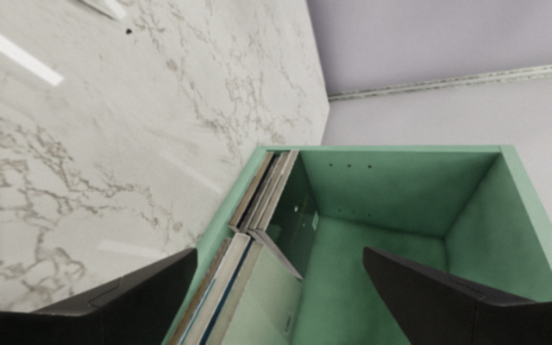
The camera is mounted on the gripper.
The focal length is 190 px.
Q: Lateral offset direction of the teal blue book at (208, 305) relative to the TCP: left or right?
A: Left.
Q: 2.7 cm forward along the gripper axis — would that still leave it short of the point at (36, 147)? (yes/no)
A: Yes.
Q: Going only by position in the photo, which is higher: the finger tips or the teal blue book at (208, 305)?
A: The finger tips.
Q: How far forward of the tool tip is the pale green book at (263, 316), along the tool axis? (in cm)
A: ~13.7 cm.
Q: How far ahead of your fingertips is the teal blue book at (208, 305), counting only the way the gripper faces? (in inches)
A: ~3.9 in.
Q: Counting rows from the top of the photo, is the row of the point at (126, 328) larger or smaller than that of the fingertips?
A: Larger.
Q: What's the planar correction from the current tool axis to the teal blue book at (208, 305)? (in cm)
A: Left by 7.2 cm, down by 10.8 cm.
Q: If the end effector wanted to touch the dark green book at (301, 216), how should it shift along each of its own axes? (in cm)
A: Right by 5.4 cm, down by 5.7 cm, forward by 24.1 cm.
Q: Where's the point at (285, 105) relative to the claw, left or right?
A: Right.
